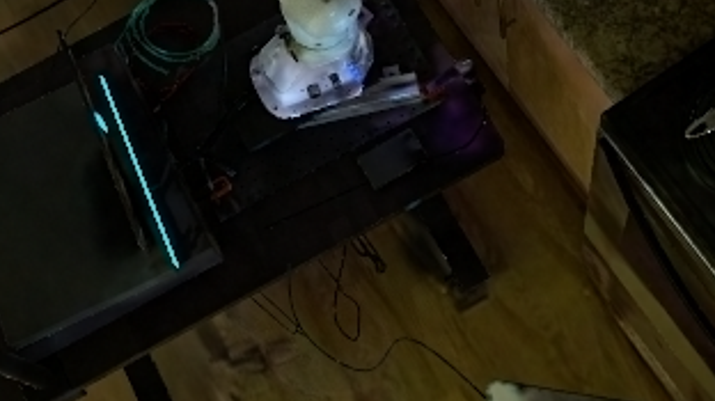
Prompt: is the laptop near (x=58, y=209) closer than 0.9 meters to the camera
Response: No

Prompt: what is distance of the surface at (x=379, y=106) to the camera
[metres]
Response: I'd say 2.08 meters.

Prompt: In terms of depth, which comes first from the camera: the surface at (x=154, y=257) or the surface at (x=562, y=234)?
Response: Should be the surface at (x=154, y=257).

